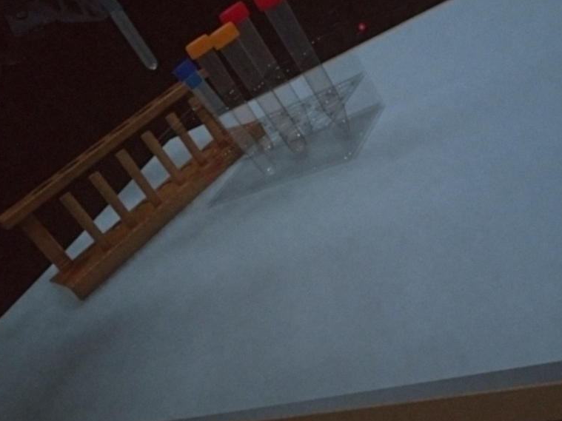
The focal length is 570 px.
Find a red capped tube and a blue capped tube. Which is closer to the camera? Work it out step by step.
Red capped tube: at (292, 27), depth ≈ 38.9 cm
Blue capped tube: at (138, 42), depth ≈ 53.1 cm
Compare the depths: 38.9 < 53.1
Closer: red capped tube
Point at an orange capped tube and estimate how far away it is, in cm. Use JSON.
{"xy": [249, 72], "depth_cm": 42.5}
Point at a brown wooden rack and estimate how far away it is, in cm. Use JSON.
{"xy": [79, 282], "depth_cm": 46.5}
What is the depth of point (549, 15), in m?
0.41
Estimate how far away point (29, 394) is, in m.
0.38
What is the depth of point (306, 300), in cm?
28.3
